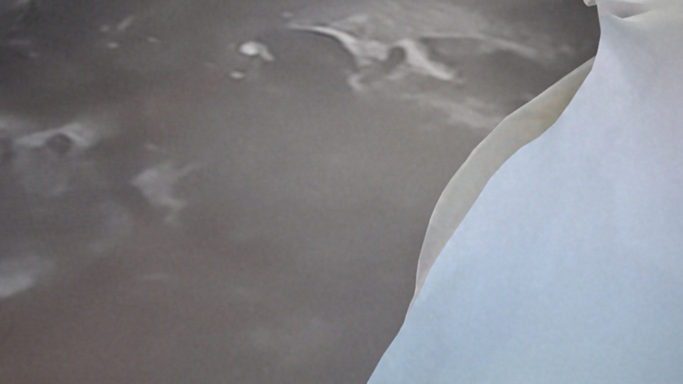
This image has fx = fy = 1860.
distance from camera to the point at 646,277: 38.1 cm
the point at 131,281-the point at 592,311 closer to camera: The point at 592,311
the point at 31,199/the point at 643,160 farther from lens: The point at 31,199
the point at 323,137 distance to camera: 64.0 cm
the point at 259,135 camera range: 64.1 cm
